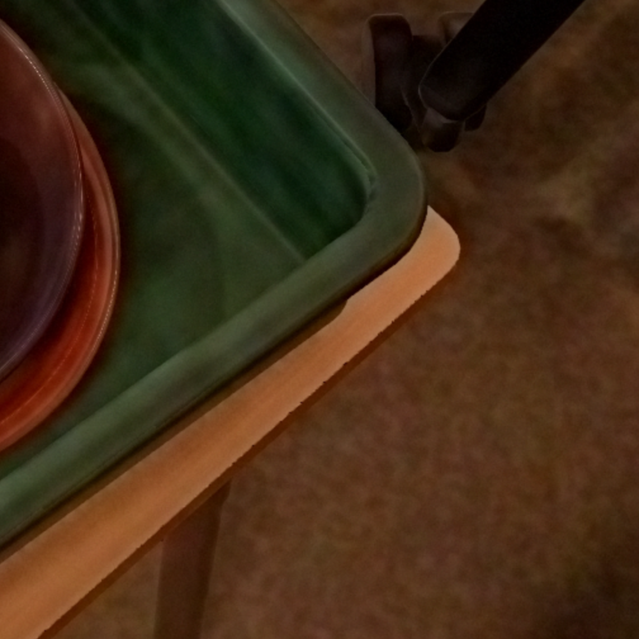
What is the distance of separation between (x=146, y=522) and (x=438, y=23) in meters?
0.589

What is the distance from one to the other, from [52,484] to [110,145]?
16.0 centimetres

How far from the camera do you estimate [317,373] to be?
811 mm

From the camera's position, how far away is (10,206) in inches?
30.99

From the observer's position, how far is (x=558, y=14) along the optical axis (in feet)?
4.131

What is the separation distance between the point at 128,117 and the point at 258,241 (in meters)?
0.059

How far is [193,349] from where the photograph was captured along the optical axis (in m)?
0.726

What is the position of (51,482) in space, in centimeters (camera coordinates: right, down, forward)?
(-7.1, 4.3, 70.6)

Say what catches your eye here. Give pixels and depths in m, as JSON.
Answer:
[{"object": "office chair", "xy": [502, 32], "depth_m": 1.251}]

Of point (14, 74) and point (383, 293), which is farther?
point (383, 293)

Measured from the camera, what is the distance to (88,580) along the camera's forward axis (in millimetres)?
778

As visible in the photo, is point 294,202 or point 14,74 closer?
point 14,74

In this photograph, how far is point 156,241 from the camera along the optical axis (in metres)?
0.820

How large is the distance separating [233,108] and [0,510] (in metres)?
0.165

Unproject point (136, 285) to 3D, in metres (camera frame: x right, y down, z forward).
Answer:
(-0.056, -0.010, 0.813)

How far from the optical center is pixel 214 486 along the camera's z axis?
80.0 centimetres

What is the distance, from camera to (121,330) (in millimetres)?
807

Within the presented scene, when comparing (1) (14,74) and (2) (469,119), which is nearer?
(1) (14,74)
